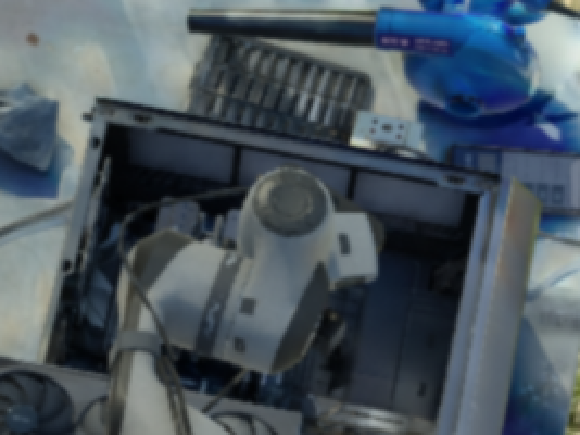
the dark slatted panel at pixel <342, 131> camera range (meters)	4.70
viewer distance to the blue air blower at pixel <470, 70> (meters)	4.62
the blue air blower at pixel <470, 70> distance from the grey rag at pixel <7, 109> (meters)	0.51
the dark slatted panel at pixel <342, 131> / the point at <474, 355> distance (meters)	0.44
the grey rag at pixel <7, 109> rearward offset from the point at <316, 257> (meters)	0.80
point-to-point distance the point at <313, 377>–the point at <320, 420> (meters)	0.07
